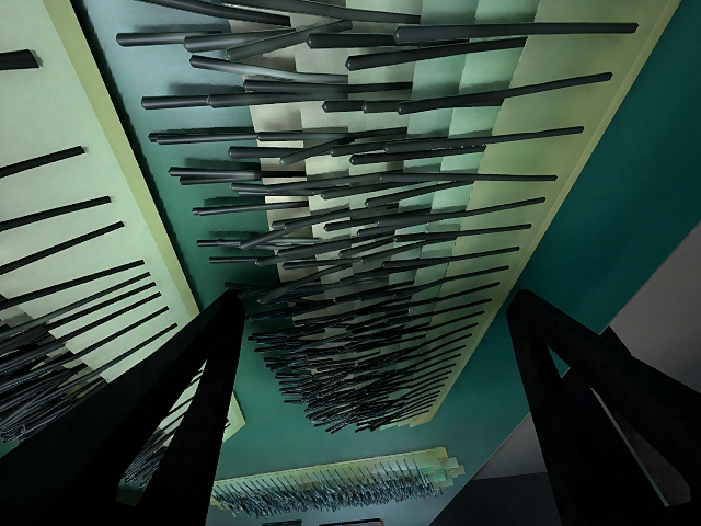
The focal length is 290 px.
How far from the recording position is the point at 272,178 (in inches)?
2.75

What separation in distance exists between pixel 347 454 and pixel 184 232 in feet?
0.97

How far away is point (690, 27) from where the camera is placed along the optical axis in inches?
2.25

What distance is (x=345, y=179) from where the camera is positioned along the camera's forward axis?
0.201 feet

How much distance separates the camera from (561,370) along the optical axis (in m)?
0.18

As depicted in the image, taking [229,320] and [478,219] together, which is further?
[229,320]

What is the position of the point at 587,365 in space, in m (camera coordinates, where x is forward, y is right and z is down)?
(0.074, 0.060, 0.026)

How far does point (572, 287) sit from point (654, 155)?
5.6 centimetres

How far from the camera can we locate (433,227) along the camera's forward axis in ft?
0.24

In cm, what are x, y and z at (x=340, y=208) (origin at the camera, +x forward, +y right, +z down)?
(7.1, -0.2, -1.3)

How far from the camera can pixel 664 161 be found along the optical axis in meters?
0.08

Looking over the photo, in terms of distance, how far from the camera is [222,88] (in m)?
0.06

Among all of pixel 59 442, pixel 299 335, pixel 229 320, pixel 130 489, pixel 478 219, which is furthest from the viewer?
pixel 130 489

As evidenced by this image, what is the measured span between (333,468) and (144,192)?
34.6 centimetres

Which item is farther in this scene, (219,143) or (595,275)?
(595,275)

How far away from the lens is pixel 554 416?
0.09 meters

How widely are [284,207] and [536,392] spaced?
9.7 cm

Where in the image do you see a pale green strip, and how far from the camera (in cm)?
(544,123), 5.8 cm
